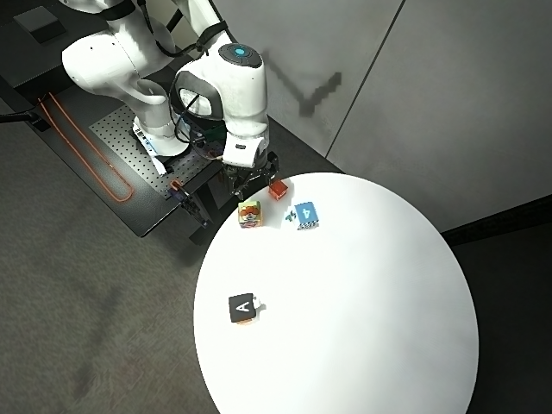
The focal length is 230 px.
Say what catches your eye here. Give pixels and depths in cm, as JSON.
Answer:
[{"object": "small red-orange cube toy", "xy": [282, 189], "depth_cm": 88.2}]

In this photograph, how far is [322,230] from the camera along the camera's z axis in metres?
0.886

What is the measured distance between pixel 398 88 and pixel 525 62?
0.430 metres

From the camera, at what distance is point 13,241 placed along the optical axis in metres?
1.457

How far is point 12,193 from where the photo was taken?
1.561 meters

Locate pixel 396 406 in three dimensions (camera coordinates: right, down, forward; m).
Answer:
(0.369, 0.612, 0.700)

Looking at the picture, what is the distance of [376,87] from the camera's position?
118.0cm

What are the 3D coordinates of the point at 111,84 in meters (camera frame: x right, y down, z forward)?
(-0.390, -0.289, 0.542)

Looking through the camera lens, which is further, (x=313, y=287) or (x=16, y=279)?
(x=16, y=279)

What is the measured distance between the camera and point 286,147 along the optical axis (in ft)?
6.180

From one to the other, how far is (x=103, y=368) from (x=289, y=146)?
6.140 ft

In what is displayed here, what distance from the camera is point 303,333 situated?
0.752 metres

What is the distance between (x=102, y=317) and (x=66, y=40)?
142.4 cm

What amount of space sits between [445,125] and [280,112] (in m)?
1.137

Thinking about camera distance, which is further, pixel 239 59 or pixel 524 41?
pixel 524 41

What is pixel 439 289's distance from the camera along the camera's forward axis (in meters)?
0.840

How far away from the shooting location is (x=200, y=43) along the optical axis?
17.66 inches

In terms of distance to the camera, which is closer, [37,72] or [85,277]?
[37,72]
